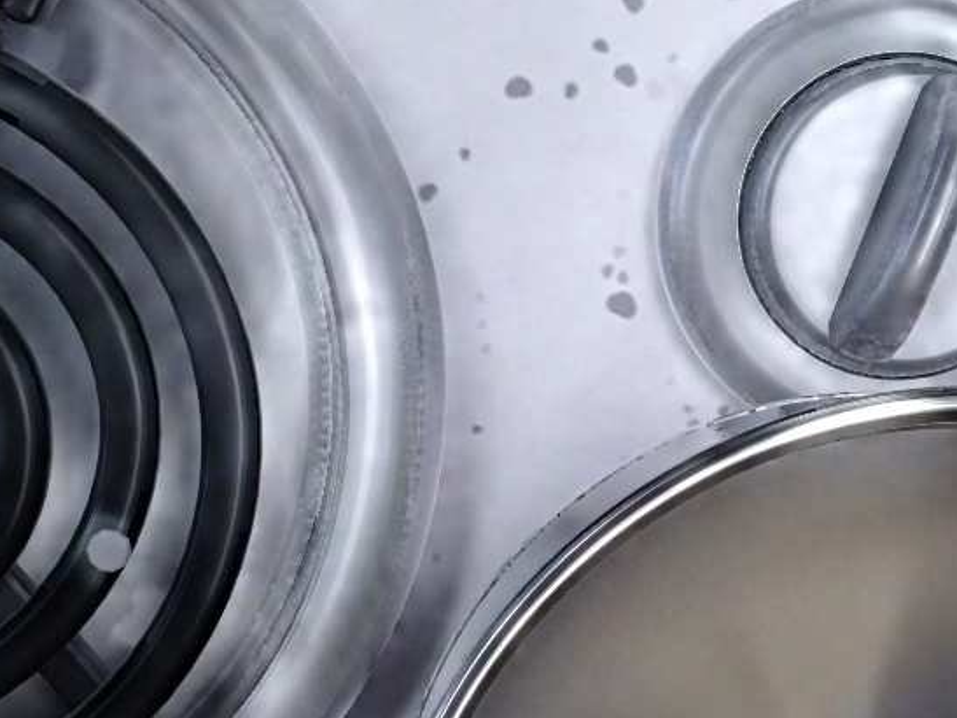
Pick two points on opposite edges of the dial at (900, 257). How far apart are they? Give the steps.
Actual size ≈ 3.5 cm
Endpoints: (900, 58), (900, 376)
Size in the image = 376 - 58 = 318 px
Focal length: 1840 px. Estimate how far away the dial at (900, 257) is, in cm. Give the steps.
Depth = focal length · actual size / size in the image = 1840 · 3.5 / 318 = 20.3 cm
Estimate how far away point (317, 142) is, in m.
0.199
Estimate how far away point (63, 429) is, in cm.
20.8
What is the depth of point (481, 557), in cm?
21.7
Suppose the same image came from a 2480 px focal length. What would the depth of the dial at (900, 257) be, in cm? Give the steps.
Depth = focal length · actual size / size in the image = 2480 · 3.5 / 318 = 27.3 cm
